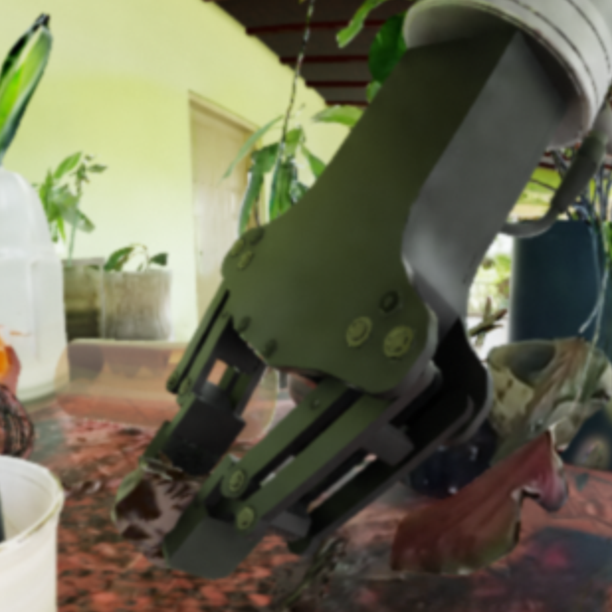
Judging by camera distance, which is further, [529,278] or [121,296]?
[121,296]

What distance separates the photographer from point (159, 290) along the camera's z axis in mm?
628

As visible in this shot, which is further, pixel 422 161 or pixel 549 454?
pixel 549 454

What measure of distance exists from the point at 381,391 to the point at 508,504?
177 mm

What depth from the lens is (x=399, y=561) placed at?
200mm

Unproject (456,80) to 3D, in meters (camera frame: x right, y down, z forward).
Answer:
(0.037, -0.052, 0.105)

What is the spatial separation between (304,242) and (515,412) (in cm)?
24.1

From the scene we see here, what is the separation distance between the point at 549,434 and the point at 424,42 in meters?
0.20

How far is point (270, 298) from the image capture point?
0.12m

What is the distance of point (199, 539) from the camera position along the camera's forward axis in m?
0.10

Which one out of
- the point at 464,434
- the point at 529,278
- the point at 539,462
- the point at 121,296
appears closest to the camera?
the point at 464,434

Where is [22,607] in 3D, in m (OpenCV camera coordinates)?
(-0.094, 0.103, 0.126)

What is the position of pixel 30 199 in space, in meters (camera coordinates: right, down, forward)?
(-0.285, -0.125, 0.463)

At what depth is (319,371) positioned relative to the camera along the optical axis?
0.295ft

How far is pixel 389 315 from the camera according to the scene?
0.275 feet

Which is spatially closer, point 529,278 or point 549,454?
point 549,454

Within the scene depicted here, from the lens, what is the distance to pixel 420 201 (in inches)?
3.77

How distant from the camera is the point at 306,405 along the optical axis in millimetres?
94

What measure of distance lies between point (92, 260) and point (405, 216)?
2.184 ft

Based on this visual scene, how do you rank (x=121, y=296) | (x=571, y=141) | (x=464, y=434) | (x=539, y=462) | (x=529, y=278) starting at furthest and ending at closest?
(x=121, y=296), (x=529, y=278), (x=539, y=462), (x=571, y=141), (x=464, y=434)

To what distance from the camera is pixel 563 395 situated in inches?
11.32

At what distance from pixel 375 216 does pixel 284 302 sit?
28 mm

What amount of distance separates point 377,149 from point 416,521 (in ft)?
0.56
